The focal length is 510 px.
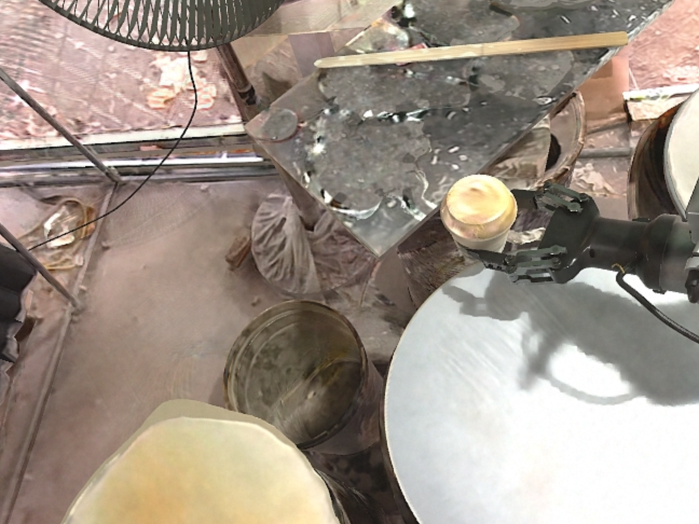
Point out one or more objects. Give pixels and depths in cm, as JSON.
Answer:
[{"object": "long wooden stick", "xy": [530, 45], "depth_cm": 78.8}, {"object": "dark slab", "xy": [330, 136], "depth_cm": 79.7}, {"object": "round disc", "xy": [681, 211], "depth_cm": 64.4}, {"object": "beige container", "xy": [479, 221], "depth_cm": 52.2}]

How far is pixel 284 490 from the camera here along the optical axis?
62.1 centimetres

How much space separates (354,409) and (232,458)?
1.249 ft

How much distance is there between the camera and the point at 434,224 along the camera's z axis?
90.1 centimetres

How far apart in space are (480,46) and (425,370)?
51.8 cm

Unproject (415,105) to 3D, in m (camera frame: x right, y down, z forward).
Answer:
(0.102, -0.240, 0.790)

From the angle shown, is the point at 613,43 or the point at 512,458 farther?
the point at 613,43

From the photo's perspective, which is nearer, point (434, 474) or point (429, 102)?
point (434, 474)

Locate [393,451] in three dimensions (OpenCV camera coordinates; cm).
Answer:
(4.9, 21.2, 57.6)

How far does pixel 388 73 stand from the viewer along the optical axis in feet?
2.72

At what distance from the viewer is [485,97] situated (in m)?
0.77

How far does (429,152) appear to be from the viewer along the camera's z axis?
747 millimetres

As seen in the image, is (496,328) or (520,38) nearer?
(496,328)

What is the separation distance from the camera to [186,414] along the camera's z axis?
695 mm

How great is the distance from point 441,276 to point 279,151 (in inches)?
18.23

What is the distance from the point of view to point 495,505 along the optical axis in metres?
0.53

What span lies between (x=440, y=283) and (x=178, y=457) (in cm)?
65.4

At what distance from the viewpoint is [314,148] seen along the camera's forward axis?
79.3 cm
